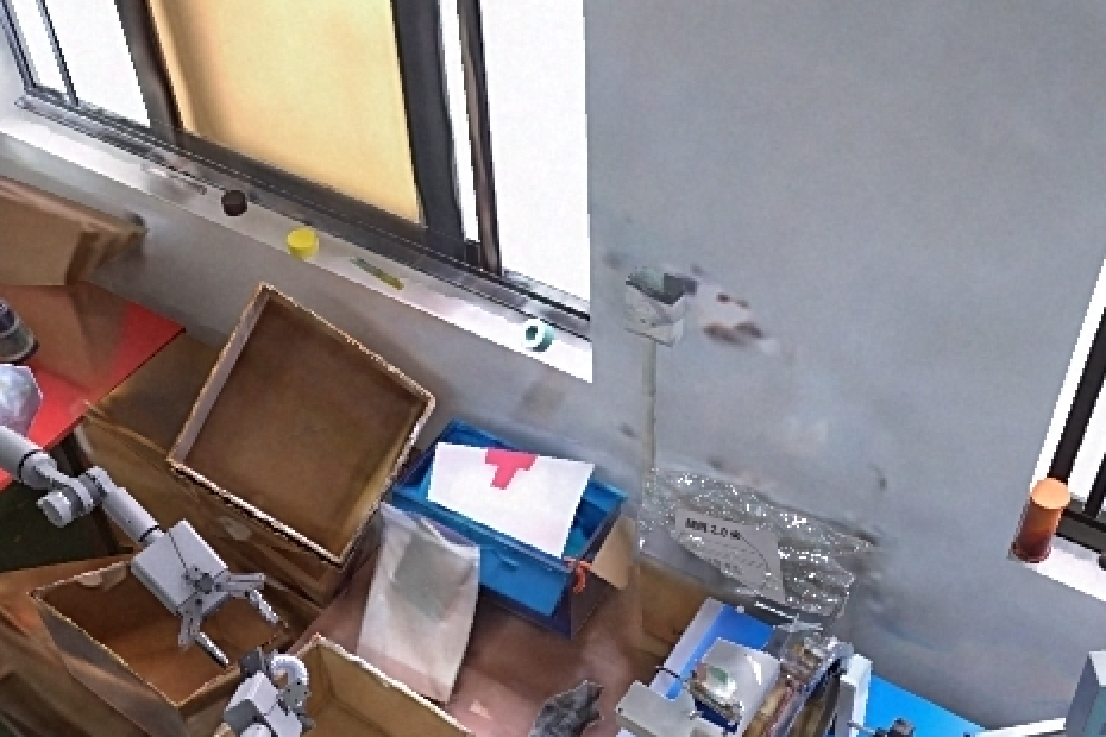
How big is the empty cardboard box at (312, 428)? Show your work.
True size ≈ 35.5 cm
Endpoints: (212, 370), (394, 476)
Size in the image = √((394 − 212)² + (476 − 370)²) = 211 px
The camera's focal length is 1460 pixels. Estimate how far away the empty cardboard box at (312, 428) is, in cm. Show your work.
Depth = focal length × true size ÷ size in the image = 1460 × 35.5 ÷ 211 = 245.6 cm
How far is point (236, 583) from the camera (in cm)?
202.6
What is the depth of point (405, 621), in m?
2.365
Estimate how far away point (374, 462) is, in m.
2.464
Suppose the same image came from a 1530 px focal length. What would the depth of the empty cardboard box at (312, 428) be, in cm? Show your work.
Depth = focal length × true size ÷ size in the image = 1530 × 35.5 ÷ 211 = 257.4 cm
